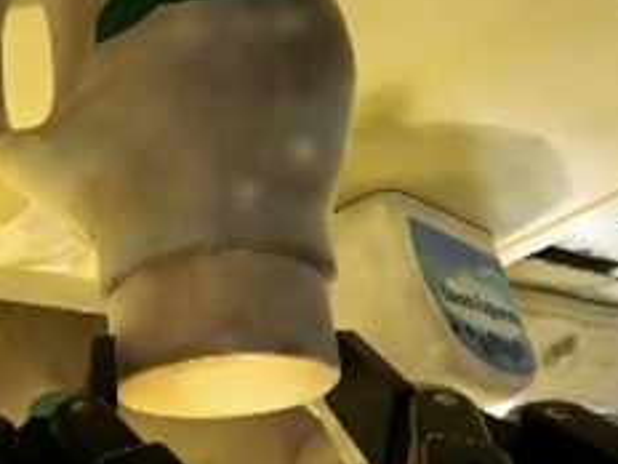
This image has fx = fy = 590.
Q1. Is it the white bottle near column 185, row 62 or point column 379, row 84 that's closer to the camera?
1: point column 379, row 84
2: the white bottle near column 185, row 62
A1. 2

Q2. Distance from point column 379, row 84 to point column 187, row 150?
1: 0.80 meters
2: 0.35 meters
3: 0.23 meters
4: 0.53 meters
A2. 2

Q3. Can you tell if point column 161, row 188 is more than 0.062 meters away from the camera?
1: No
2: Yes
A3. 2

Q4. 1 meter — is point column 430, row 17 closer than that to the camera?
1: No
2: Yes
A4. 2

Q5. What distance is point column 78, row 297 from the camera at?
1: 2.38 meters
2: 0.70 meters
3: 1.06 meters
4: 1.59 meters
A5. 2

